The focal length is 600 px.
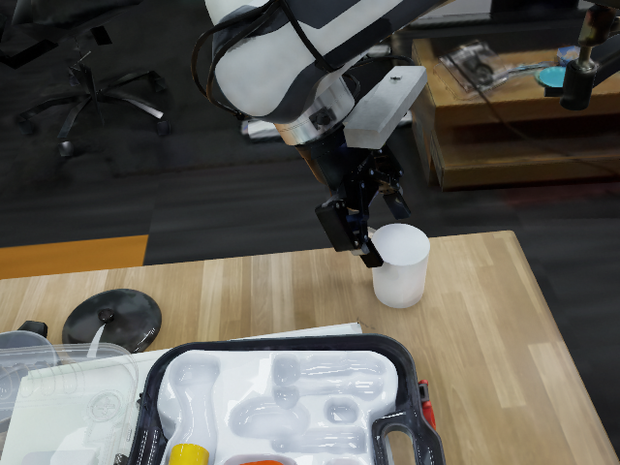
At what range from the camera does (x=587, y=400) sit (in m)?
0.644

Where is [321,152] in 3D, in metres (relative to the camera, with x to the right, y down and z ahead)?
(0.012, -0.085, 0.636)

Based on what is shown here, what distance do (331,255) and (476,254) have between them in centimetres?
19.7

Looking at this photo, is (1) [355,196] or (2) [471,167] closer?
(1) [355,196]

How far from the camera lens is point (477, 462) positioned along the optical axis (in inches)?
23.70

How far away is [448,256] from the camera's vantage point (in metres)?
0.816

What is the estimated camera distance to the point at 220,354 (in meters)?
0.526

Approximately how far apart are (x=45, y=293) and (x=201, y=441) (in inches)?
17.38

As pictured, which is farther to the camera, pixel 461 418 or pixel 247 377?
pixel 461 418

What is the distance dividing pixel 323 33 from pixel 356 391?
0.286 metres

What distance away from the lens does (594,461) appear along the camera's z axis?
59.5 centimetres

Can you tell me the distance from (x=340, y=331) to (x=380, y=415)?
4.78 inches

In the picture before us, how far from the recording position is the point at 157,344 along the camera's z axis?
737mm

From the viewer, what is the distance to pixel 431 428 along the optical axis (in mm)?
464

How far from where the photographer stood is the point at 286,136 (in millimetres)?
635

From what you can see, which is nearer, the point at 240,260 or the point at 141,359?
the point at 141,359

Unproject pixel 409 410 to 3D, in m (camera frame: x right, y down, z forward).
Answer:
(0.081, 0.144, 0.487)
